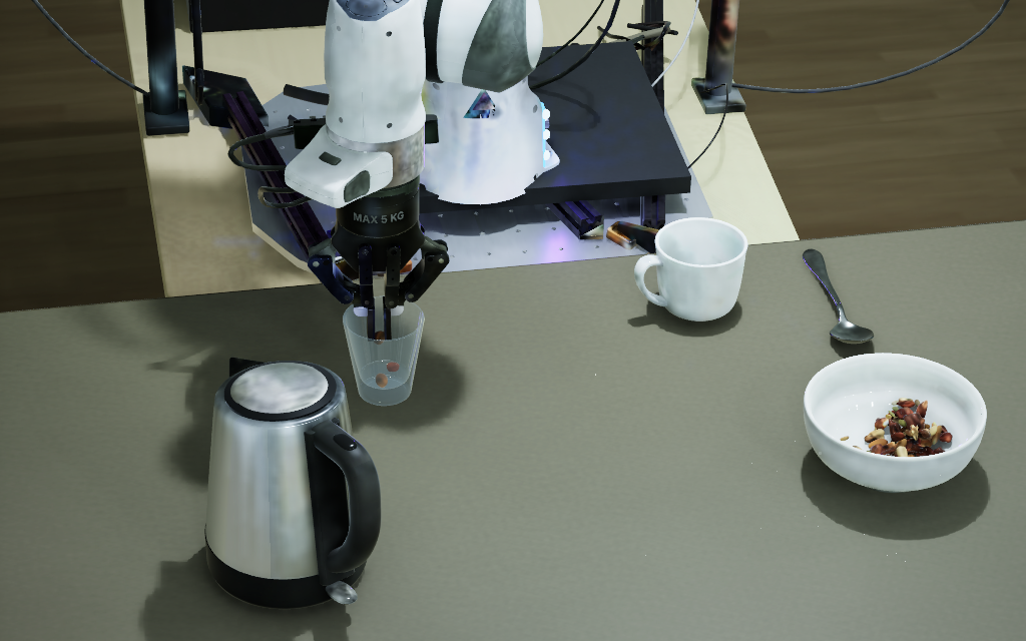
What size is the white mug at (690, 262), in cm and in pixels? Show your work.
Real span ~ 10.5 cm
Edges: (677, 316), (702, 217)
Span in the image = sqrt((702 - 677)**2 + (316 - 217)**2) = 102 px
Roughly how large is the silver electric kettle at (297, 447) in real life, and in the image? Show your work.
Real span ~ 20.9 cm
Edges: (286, 609), (304, 361)
Span in the image = sqrt((304 - 286)**2 + (609 - 361)**2) = 249 px
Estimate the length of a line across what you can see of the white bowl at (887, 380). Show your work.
Real span ~ 16.0 cm
Edges: (804, 423), (985, 423)
Span in the image = 985 - 804 = 181 px
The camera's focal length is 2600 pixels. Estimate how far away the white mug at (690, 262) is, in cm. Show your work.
Depth = focal length * real span / span in the image = 2600 * 10.5 / 102 = 267.6 cm
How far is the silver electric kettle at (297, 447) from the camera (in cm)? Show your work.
Depth = focal length * real span / span in the image = 2600 * 20.9 / 249 = 218.2 cm
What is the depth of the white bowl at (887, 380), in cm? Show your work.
Depth = focal length * real span / span in the image = 2600 * 16.0 / 181 = 229.8 cm
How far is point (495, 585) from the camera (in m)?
2.223
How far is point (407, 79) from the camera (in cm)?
223.7
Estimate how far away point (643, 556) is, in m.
2.258
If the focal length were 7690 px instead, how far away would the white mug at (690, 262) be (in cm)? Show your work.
Depth = focal length * real span / span in the image = 7690 * 10.5 / 102 = 791.6 cm
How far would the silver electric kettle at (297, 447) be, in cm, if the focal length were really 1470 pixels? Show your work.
Depth = focal length * real span / span in the image = 1470 * 20.9 / 249 = 123.4 cm
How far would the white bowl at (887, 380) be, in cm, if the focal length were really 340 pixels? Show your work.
Depth = focal length * real span / span in the image = 340 * 16.0 / 181 = 30.1 cm
